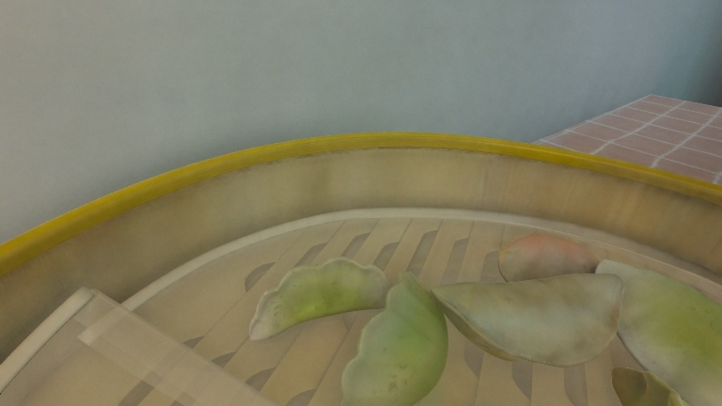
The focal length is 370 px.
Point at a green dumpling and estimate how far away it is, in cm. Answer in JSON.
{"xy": [416, 360], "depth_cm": 9.2}
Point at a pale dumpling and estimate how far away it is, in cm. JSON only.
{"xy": [535, 327], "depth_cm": 9.9}
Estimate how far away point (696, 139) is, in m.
0.358
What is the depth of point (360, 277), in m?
0.116
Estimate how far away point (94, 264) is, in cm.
10.9
